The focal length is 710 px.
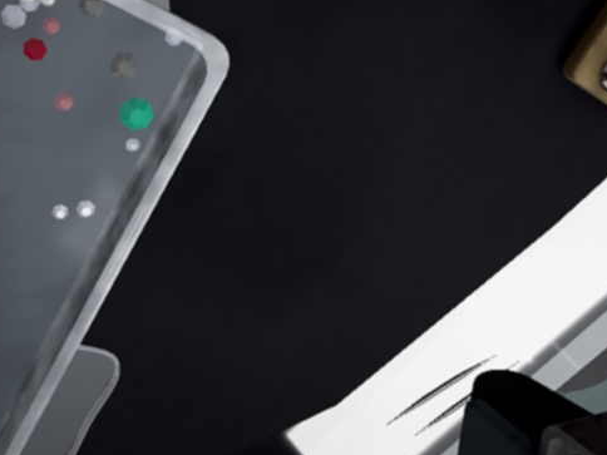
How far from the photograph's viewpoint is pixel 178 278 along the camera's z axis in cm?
16.4

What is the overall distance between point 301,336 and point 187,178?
56 millimetres

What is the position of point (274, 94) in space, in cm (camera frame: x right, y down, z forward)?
(-0.6, -2.8, 15.1)

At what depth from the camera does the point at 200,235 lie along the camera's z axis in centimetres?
16.1

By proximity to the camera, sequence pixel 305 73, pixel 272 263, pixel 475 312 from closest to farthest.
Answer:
1. pixel 305 73
2. pixel 272 263
3. pixel 475 312

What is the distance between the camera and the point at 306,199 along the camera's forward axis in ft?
0.55

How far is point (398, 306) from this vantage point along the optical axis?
0.628ft

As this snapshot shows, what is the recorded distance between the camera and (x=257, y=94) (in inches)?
5.90

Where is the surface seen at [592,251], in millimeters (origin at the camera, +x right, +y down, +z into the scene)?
(80, 7, 205)

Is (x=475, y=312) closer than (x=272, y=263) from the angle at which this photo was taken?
No

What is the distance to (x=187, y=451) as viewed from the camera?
191mm

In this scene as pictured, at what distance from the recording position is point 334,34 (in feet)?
0.49

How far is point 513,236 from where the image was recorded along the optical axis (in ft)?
0.63

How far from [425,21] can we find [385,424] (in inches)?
4.59

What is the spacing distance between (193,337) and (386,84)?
0.250 ft

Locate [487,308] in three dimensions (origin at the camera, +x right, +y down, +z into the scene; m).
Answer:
(0.051, 0.023, 0.203)

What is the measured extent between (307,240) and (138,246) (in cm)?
4.1

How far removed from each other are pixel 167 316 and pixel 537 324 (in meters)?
0.11

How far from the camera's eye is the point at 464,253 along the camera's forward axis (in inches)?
7.49

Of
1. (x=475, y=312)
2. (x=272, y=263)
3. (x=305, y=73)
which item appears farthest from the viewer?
(x=475, y=312)

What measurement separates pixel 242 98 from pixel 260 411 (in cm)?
8.9

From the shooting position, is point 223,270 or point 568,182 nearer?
point 223,270

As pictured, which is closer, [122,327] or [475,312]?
[122,327]
